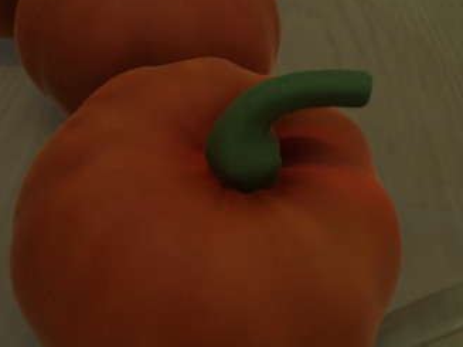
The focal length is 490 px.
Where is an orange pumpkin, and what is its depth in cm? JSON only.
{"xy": [237, 339], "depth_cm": 7.1}
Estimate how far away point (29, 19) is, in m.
0.14
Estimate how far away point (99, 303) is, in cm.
7.5
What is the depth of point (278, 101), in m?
0.08
